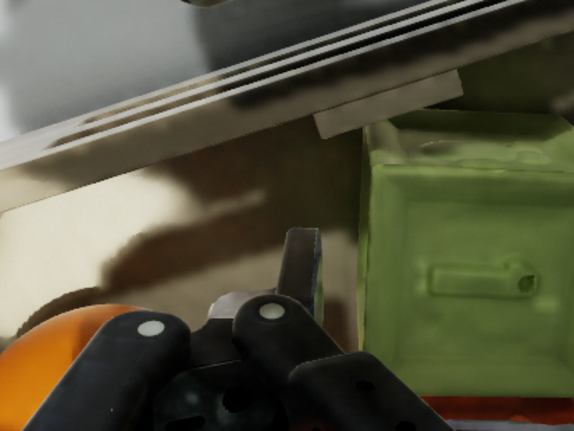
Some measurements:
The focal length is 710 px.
- how far away is the lime green cube at pixel (521, 209) from the spot at (210, 238)
Measure in mm. Digits only.
= 94
- What's the camera's distance to the lime green cube at pixel (521, 209)? Measure in mm. Digits only.
= 146
- the camera and the spot at (210, 238) less than 100 millimetres apart?
= no
- camera to the spot at (444, 15) distance pls
Measure in mm. Digits only.
= 151
- Measure the spot at (412, 232) to the spot at (267, 139), straight line. Measure in mm. Digits only.
= 60
- Find which of the spot at (482, 326) and the spot at (291, 157) lies farther from the camera.
= spot at (291, 157)
